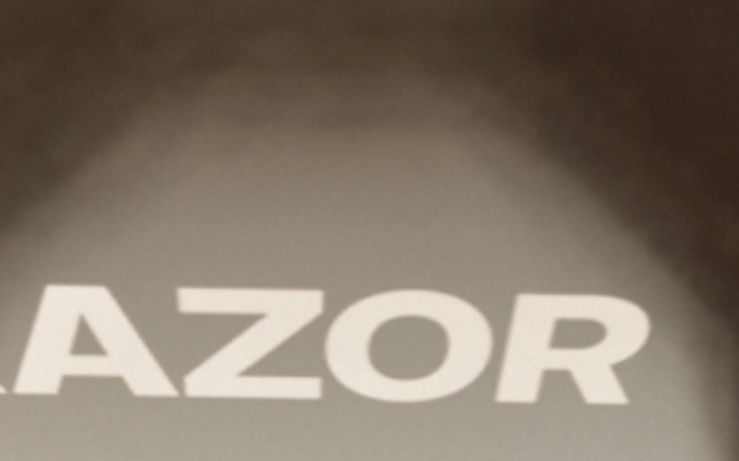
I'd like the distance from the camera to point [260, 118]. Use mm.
Approx. 51 mm.
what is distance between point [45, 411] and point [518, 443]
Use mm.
Approx. 25 mm.
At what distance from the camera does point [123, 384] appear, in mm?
Approx. 64 mm.
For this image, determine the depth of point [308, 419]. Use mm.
Approx. 67 mm.
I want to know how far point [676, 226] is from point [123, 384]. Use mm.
Approx. 28 mm.
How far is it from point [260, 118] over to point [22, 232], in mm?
Approx. 13 mm.
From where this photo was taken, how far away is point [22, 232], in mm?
Approx. 56 mm.
